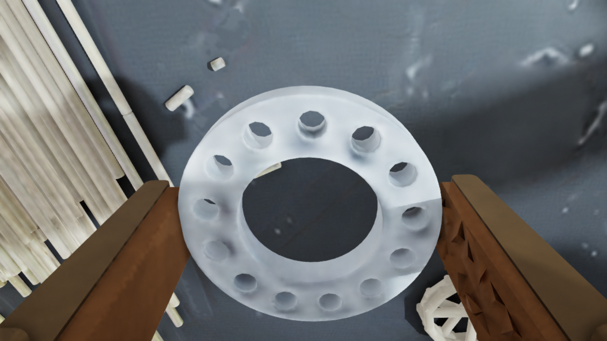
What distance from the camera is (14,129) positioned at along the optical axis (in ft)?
0.555

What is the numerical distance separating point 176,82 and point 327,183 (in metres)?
0.085

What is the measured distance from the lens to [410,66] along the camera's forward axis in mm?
162

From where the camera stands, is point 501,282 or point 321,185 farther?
point 321,185

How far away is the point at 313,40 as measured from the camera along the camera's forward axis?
0.520 feet

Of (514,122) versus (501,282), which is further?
(514,122)

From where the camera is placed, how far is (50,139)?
0.176 metres

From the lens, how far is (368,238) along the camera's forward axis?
0.069 metres

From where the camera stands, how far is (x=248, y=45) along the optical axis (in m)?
0.160

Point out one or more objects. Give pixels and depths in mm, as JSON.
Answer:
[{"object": "stick wheel", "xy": [435, 311], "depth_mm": 207}, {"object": "wooden skewer", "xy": [66, 5], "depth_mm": 151}, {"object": "wooden stick", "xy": [23, 252], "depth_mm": 192}]

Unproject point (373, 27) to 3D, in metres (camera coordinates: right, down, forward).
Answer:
(0.029, -0.059, 0.155)

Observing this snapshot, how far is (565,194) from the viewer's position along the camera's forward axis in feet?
0.611

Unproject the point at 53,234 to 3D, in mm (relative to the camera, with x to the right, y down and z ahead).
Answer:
(-127, 32, 192)

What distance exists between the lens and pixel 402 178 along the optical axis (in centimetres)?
6.2

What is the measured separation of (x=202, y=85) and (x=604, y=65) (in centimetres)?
17.2

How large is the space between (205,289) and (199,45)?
0.138 m

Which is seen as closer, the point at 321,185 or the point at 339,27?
the point at 339,27

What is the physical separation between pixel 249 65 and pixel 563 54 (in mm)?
132
